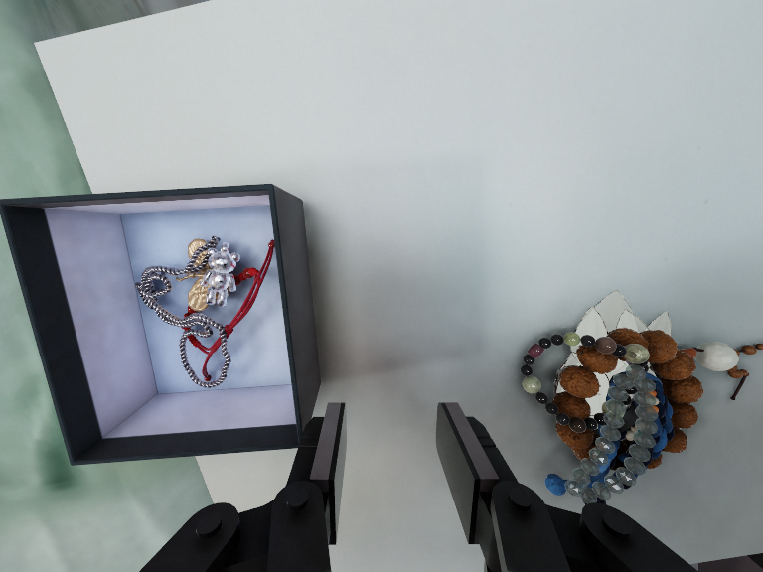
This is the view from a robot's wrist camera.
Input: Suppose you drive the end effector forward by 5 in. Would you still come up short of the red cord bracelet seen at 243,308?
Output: No.
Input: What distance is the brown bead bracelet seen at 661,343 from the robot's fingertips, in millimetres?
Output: Estimated at 171 mm.
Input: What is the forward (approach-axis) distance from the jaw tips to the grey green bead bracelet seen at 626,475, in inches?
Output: 1.6 in or so.
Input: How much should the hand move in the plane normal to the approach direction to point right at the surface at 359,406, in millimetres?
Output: Move the gripper 15 mm to the left and 42 mm down.
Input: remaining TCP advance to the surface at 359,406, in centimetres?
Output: 7.8 cm forward.
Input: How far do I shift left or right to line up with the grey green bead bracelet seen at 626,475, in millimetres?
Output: 134 mm to the right, more or less.
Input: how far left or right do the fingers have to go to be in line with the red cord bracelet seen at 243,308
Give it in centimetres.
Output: About 7.3 cm to the left, I think.
